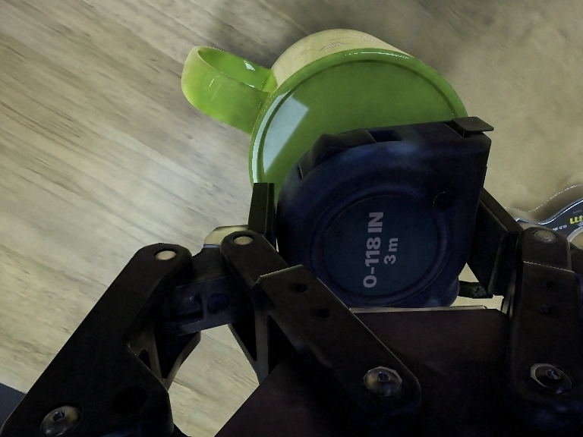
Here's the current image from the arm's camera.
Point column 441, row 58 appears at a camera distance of 251 millimeters.
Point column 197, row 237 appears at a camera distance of 296 millimeters.
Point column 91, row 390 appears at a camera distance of 76 millimeters.
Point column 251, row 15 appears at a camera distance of 242 millimeters.
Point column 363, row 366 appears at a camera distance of 74 millimeters.
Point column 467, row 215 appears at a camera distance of 138 millimeters.
